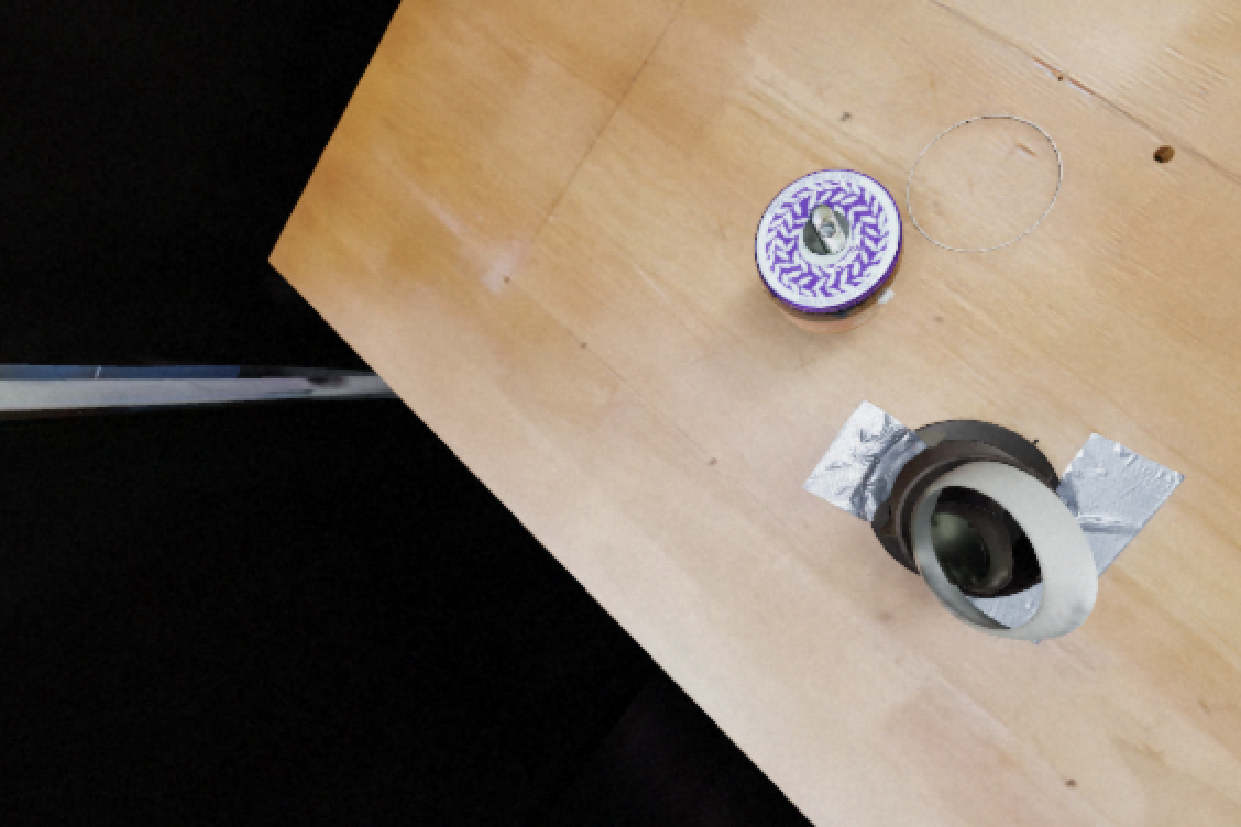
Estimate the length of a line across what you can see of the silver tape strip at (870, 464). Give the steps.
Physical size ≈ 6.8 cm
Opposite edges: (840, 509), (899, 422)
Size in pixels = √((899 − 840)² + (509 − 422)²) = 105 px
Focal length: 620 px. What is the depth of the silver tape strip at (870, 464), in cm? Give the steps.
Depth = focal length × physical size ÷ size in pixels = 620 × 6.8 ÷ 105 = 40.2 cm
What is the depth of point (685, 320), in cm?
45.7
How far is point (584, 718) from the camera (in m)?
0.857
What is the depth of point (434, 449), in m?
1.050
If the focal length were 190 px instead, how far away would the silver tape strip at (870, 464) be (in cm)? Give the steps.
Depth = focal length × physical size ÷ size in pixels = 190 × 6.8 ÷ 105 = 12.3 cm
